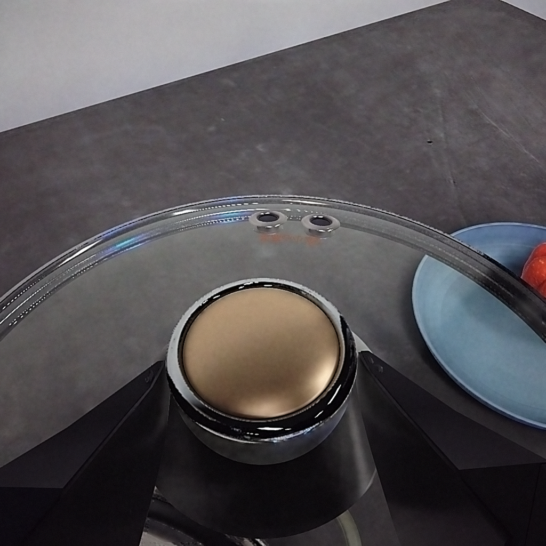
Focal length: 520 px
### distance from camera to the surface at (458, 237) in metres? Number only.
0.455

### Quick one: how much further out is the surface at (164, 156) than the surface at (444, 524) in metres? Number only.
0.497

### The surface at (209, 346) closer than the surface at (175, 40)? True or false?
true

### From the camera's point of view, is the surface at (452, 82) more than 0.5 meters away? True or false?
true

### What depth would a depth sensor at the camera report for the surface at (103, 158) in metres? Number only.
0.579

